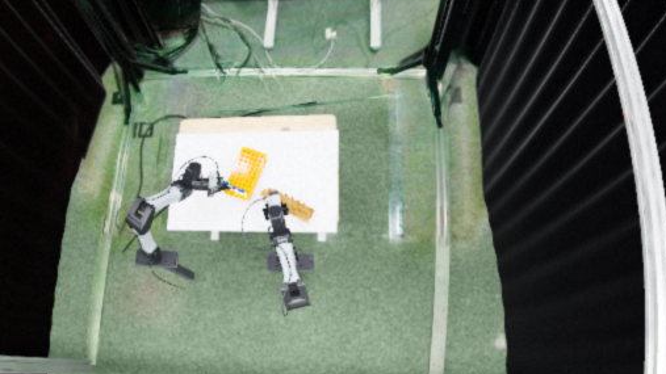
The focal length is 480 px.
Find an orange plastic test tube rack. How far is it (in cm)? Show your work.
Location: (247, 167)
Edges: (236, 198), (255, 150)
Apparent size = sqrt((255 - 236)^2 + (198 - 150)^2) = 52 px
Actual size ≈ 24.4 cm
Depth = focal length * actual size / apparent size = 480 * 24.4 / 52 = 225.2 cm
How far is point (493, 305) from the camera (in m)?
2.417
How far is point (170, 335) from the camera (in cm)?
261.4
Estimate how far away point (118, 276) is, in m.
2.773
